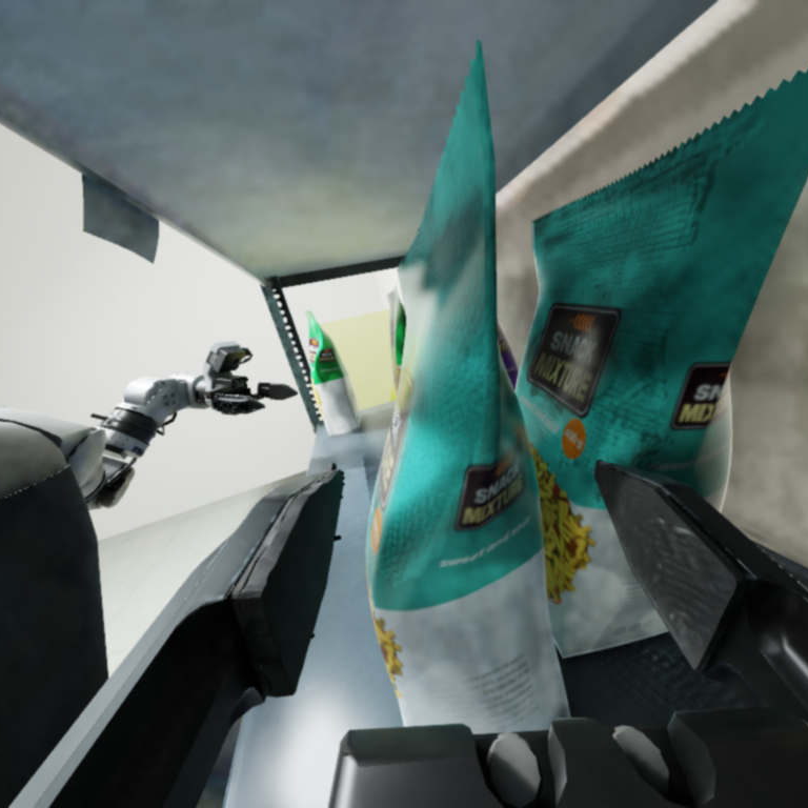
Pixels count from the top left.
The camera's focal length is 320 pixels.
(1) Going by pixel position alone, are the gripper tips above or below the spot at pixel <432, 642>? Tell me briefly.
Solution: In the picture, the gripper tips are above the spot at pixel <432, 642>.
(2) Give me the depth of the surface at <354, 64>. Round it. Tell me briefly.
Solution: Close to 21 centimetres.
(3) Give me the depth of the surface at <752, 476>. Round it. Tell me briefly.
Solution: Close to 27 centimetres.
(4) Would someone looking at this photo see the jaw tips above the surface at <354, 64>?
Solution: Nope.
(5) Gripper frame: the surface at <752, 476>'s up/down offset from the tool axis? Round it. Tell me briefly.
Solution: 10 centimetres down in the wrist view.
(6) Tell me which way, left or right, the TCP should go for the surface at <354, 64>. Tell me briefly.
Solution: Left!
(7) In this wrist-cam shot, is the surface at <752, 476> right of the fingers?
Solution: yep
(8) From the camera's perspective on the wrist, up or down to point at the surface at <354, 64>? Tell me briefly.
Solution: Up, toward the surface at <354, 64>.
